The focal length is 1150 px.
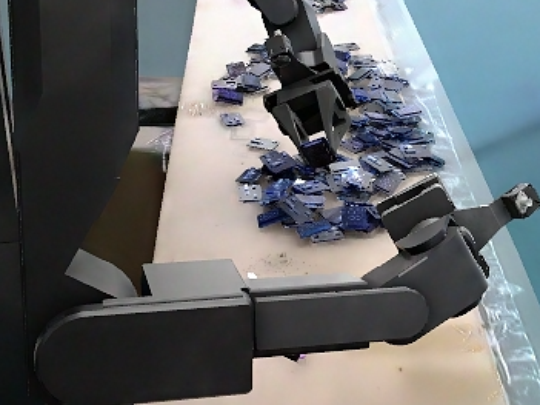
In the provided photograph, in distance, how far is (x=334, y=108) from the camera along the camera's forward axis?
4.509ft

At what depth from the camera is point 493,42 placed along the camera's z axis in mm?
2167

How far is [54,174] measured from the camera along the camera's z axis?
849 millimetres

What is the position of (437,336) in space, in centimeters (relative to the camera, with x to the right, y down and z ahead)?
(19.1, 15.3, 130.3)

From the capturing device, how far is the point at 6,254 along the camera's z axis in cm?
111.3

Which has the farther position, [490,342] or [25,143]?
[490,342]

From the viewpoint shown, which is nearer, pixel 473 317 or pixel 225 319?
pixel 225 319

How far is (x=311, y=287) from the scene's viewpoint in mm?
938

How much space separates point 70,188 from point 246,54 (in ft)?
4.232

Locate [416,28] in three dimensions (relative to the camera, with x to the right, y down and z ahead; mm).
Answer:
(286, -341, 2229)

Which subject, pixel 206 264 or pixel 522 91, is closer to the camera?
pixel 206 264

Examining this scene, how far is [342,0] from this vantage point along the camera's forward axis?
2.372 meters

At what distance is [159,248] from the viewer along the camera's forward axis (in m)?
1.492

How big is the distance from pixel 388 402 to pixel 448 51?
3.513 feet

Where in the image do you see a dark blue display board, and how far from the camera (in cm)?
[313,154], 134.0 cm

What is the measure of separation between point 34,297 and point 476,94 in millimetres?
1220

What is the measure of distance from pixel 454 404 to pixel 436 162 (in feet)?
1.838

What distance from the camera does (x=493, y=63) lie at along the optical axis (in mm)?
2068
